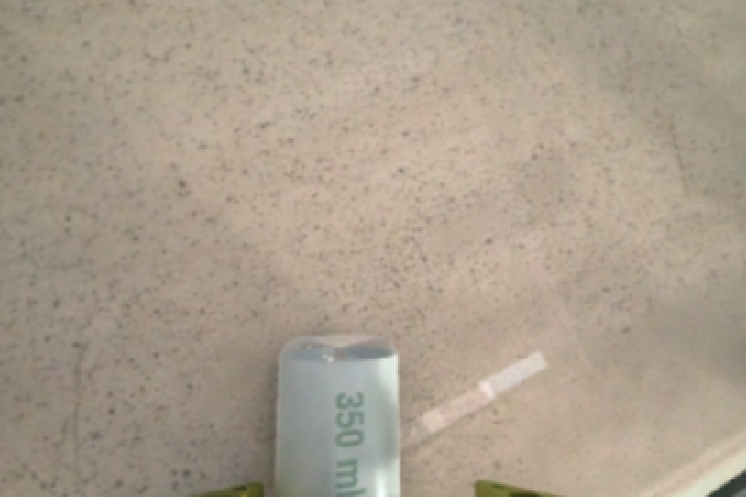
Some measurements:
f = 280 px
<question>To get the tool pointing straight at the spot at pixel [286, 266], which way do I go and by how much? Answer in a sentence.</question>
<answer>To face the spot at pixel [286, 266] head-on, the hand should translate 51 mm left and 106 mm up.</answer>
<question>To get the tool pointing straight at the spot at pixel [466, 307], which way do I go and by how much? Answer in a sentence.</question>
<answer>To face the spot at pixel [466, 307] head-on, the hand should translate 62 mm right and 80 mm up.</answer>
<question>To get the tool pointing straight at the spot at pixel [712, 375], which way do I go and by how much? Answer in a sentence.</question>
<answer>To face the spot at pixel [712, 375] head-on, the hand should translate 234 mm right and 33 mm up.</answer>
